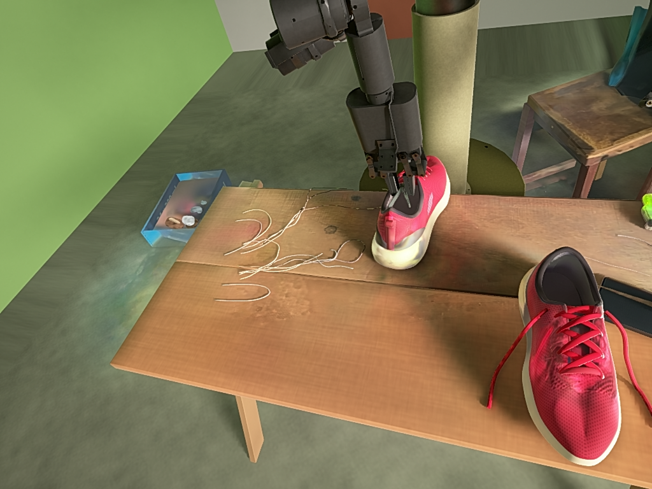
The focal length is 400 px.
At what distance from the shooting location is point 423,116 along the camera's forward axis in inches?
44.24

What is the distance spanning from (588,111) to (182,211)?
1773mm

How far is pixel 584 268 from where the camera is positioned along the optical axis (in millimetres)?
564

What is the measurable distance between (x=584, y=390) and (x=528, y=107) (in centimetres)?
118.0

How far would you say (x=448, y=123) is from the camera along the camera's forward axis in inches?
43.42

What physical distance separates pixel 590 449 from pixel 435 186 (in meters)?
0.48

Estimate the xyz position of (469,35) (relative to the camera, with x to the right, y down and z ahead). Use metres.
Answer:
(0.341, -0.495, 0.949)

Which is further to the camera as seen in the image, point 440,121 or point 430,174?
point 440,121

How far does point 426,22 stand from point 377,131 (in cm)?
52.2

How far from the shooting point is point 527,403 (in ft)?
1.75

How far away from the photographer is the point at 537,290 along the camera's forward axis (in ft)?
1.85

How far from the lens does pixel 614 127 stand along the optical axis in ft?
3.86

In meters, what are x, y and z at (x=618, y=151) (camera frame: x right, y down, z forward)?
(0.831, -0.265, 1.135)

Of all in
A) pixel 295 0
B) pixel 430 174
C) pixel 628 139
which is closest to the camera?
pixel 295 0

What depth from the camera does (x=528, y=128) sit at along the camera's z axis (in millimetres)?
1452

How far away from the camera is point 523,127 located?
145.2 centimetres

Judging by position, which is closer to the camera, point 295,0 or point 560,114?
point 295,0
